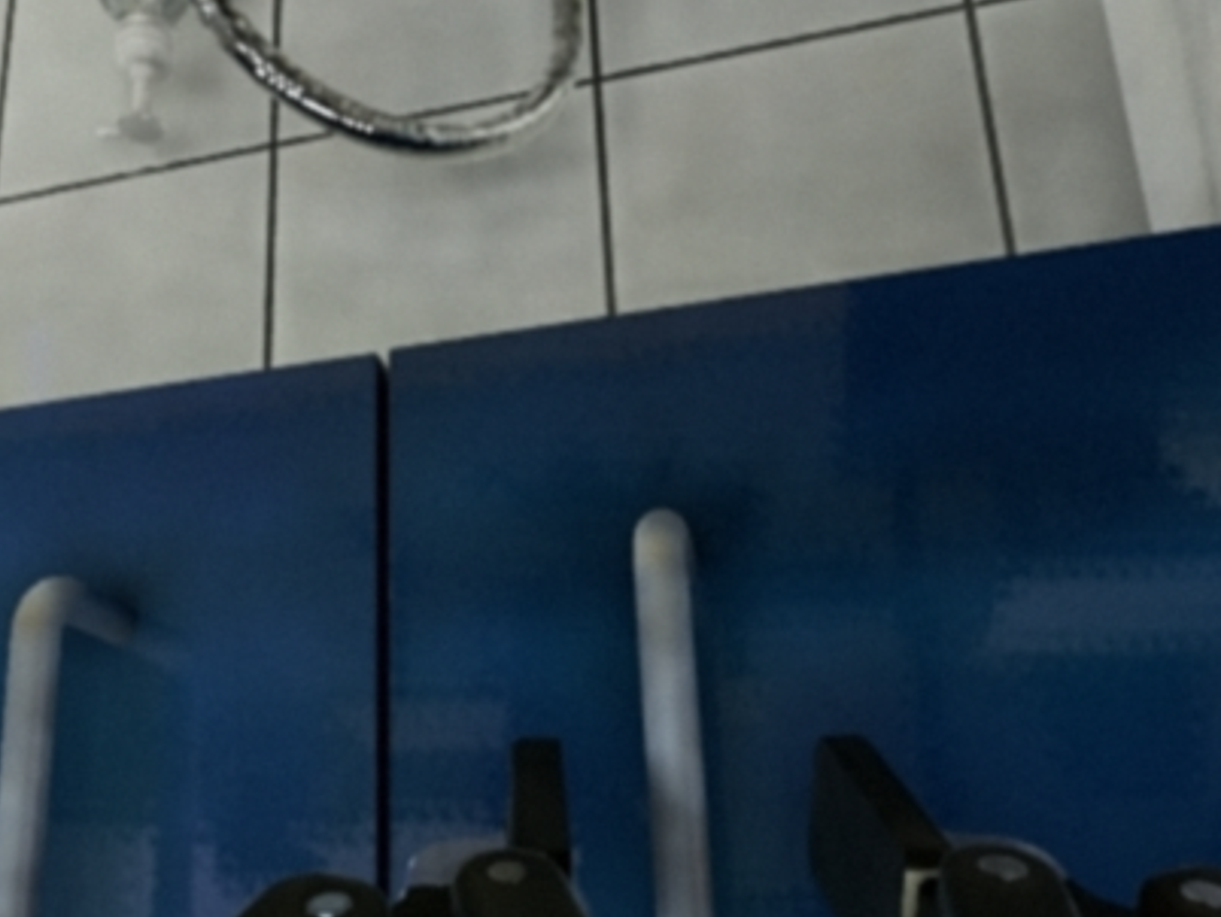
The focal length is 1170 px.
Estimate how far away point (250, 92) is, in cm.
74.1
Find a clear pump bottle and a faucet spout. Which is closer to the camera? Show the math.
Clear pump bottle: at (156, 40), depth ≈ 67.5 cm
Faucet spout: at (423, 144), depth ≈ 53.0 cm
Comparison: 53.0 < 67.5
Closer to the camera: faucet spout
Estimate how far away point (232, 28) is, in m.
0.498
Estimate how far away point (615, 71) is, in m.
0.676
